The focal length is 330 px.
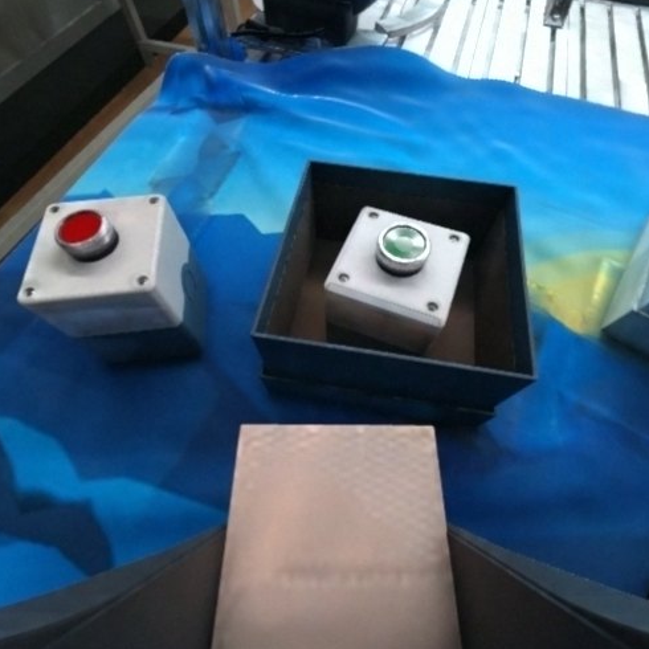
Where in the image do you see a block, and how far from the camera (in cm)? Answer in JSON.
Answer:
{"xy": [306, 616], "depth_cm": 7.0}

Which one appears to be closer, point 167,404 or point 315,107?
point 167,404

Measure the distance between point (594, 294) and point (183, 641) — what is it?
13.53 inches

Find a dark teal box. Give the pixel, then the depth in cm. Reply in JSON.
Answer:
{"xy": [337, 395], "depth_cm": 21.1}

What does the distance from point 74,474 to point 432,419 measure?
0.24 m

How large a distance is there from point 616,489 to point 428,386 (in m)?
0.15

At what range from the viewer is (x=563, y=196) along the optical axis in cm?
33.1

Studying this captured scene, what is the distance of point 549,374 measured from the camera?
0.24 metres

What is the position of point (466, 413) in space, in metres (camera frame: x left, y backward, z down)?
(-0.090, -0.197, 0.059)

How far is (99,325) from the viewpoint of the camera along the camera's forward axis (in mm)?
204

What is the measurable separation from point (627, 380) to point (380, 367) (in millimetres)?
205

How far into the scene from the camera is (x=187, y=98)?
0.42 metres

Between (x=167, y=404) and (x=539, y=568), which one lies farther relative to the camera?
(x=167, y=404)

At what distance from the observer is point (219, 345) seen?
25.5 centimetres

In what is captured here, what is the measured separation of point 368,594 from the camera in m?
0.07

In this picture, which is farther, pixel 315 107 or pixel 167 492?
pixel 315 107

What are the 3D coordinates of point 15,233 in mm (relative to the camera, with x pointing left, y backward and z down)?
(1044, -1192, -284)

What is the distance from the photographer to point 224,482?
193 millimetres

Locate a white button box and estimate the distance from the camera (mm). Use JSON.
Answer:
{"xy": [378, 274], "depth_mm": 189}

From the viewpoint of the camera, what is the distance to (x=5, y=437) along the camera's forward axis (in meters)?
0.22
